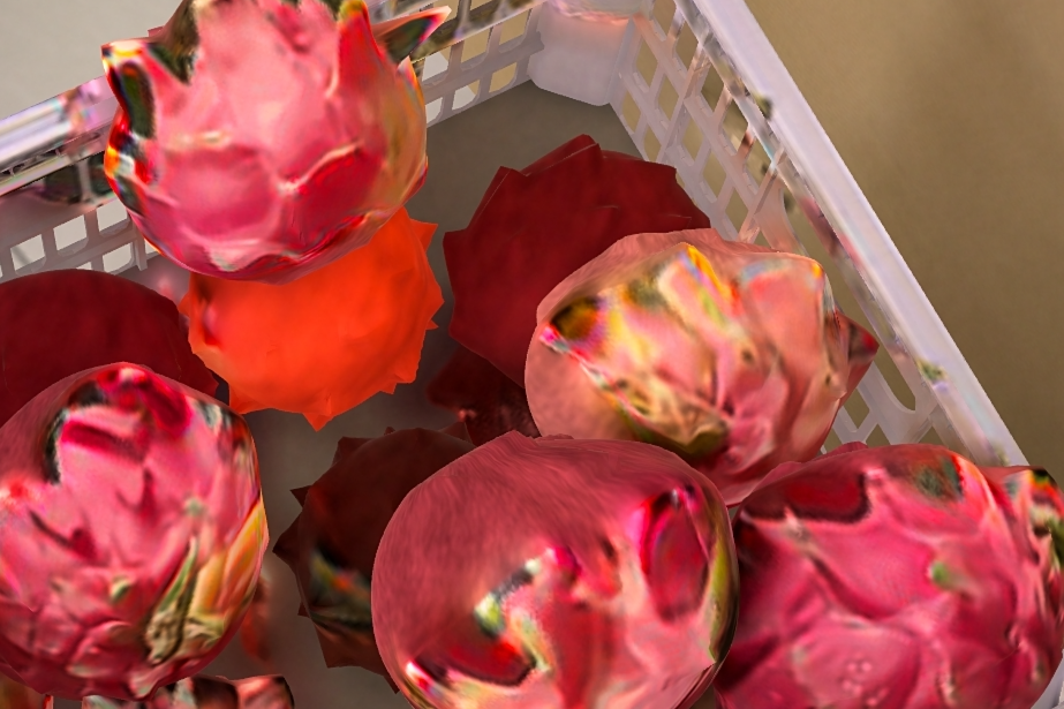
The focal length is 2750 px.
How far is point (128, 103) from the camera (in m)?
0.842
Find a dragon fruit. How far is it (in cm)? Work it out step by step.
Location: (454, 608)
Endpoints: (373, 569), (738, 569)
Apparent size = 738 - 373 = 365 px
Physical size ≈ 10.7 cm
Depth = focal length × physical size / apparent size = 2750 × 10.7 / 365 = 80.6 cm
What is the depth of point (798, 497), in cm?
81.8
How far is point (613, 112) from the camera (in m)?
1.031
